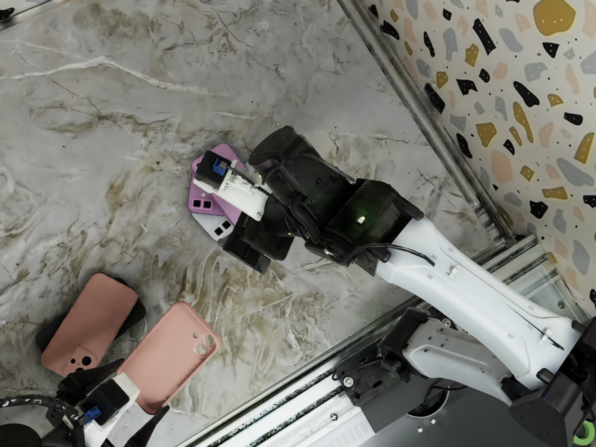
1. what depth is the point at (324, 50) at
about 1072 millimeters
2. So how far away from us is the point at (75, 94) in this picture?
about 993 millimeters
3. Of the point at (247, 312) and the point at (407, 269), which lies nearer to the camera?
the point at (407, 269)
